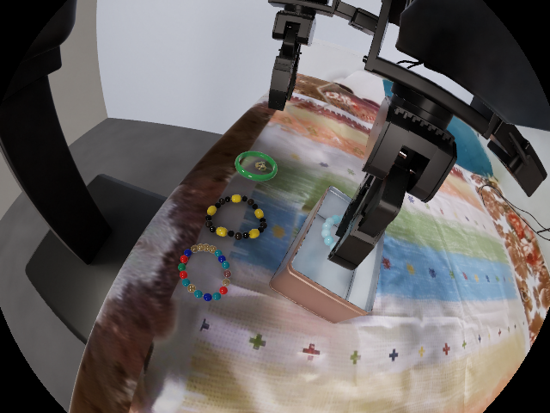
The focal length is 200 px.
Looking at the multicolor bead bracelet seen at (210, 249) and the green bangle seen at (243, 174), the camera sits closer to the multicolor bead bracelet.
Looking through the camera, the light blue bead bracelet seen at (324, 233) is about 24.3 cm away.
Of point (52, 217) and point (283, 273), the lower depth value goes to point (283, 273).
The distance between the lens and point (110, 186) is 61.1 cm.
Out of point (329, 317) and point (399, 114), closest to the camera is point (399, 114).
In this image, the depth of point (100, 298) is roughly 35.5 cm.
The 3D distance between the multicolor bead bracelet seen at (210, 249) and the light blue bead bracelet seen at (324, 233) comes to 13.8 cm.
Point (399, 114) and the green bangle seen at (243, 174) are 26.5 cm apart.
